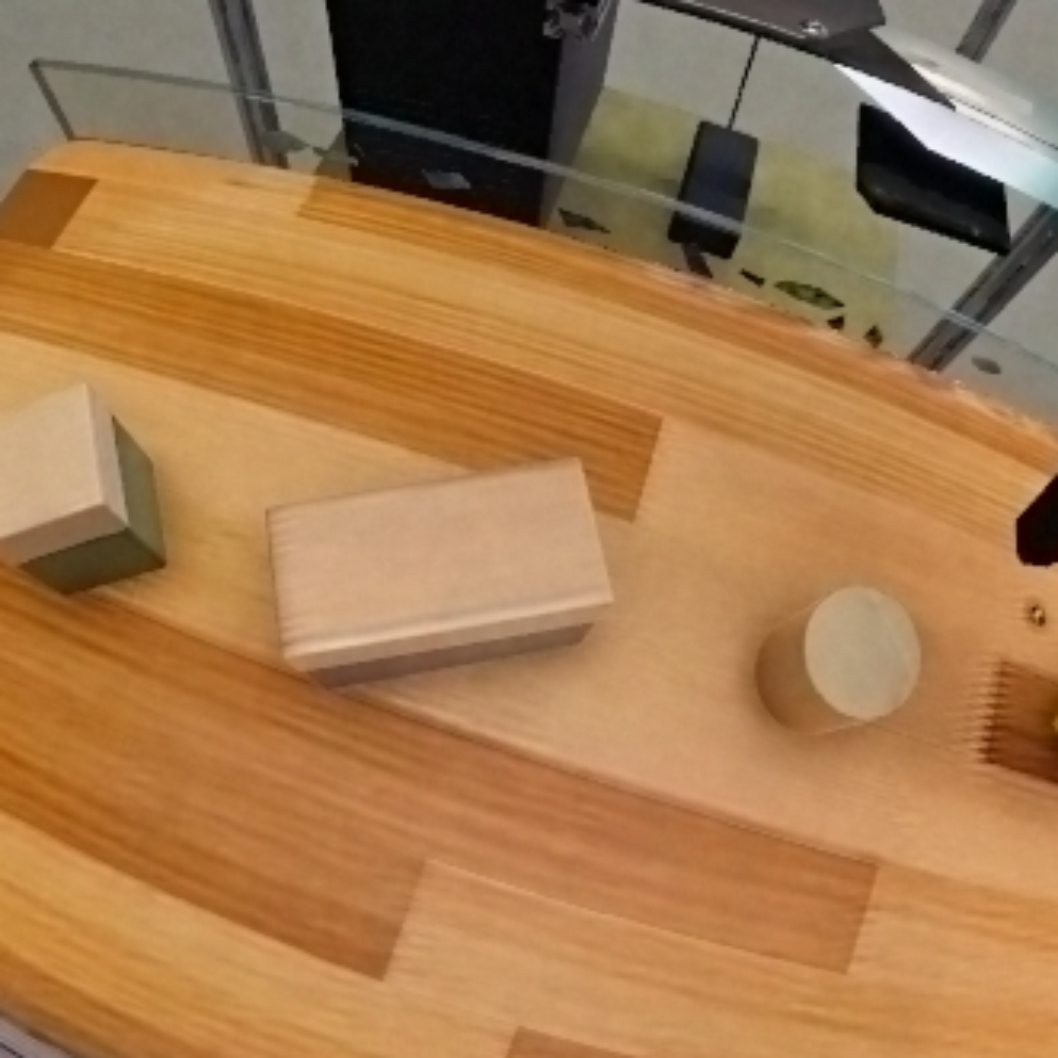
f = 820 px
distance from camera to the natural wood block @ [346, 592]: 14.5 cm
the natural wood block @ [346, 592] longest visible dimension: 5.9 cm
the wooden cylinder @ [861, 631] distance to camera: 15.8 cm
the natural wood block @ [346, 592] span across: 3.1 cm
